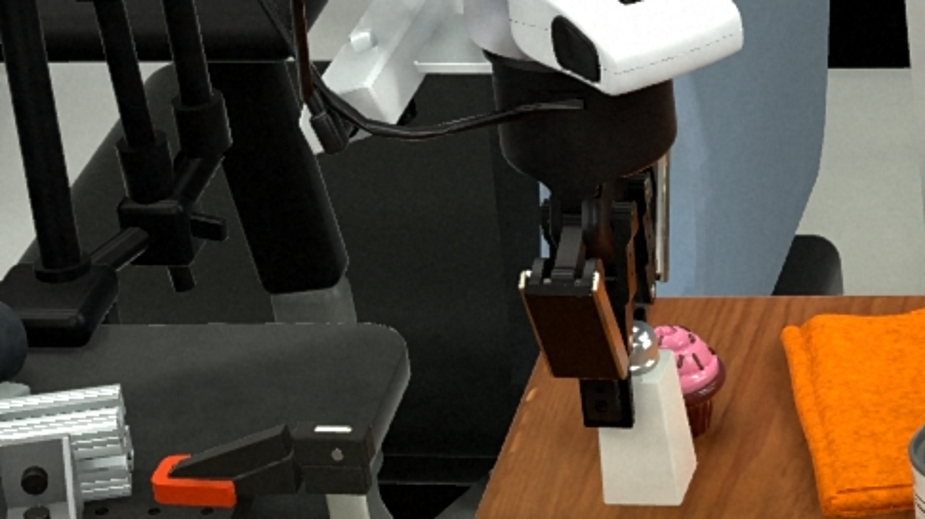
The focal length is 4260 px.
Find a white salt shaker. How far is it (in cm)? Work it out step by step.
Location: (651, 470)
Endpoints: (647, 324), (647, 505)
Span in pixels = 505 - 324 = 181 px
Actual span ≈ 8.2 cm
Depth = focal length · actual span / span in pixels = 4260 · 8.2 / 181 = 193.0 cm
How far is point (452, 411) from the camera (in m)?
2.666
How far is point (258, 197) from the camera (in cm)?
251.4
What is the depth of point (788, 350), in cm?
200.7
